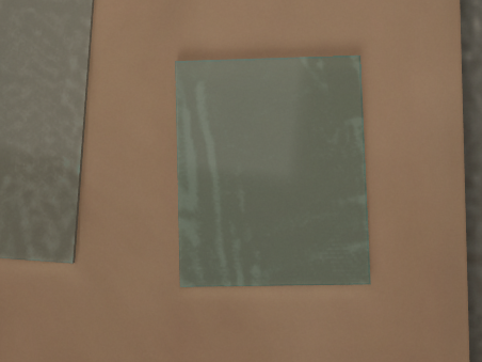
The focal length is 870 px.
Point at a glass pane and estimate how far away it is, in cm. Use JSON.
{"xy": [278, 182], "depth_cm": 20.6}
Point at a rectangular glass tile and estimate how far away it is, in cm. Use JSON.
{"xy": [14, 162], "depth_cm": 21.1}
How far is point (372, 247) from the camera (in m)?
0.20
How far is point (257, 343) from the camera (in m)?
0.20
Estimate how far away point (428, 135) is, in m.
0.21
